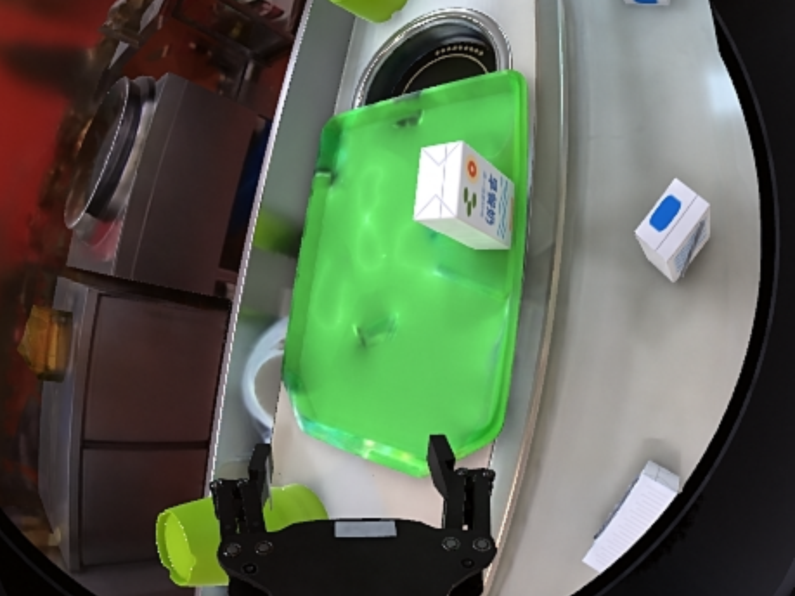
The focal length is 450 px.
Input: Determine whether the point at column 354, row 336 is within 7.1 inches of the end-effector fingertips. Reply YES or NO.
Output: NO
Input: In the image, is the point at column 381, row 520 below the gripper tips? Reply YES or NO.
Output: YES
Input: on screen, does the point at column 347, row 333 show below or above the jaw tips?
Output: above
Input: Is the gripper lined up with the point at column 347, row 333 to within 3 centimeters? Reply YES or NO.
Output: NO
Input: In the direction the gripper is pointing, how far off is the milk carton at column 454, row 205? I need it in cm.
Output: 15.2
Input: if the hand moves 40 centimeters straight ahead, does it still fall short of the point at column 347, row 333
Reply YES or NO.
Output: NO
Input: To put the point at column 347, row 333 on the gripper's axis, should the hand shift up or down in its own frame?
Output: down
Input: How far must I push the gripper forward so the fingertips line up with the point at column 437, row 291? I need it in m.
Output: 0.248
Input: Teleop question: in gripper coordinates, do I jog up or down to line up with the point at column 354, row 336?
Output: down
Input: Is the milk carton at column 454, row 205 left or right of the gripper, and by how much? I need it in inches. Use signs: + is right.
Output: 3.2
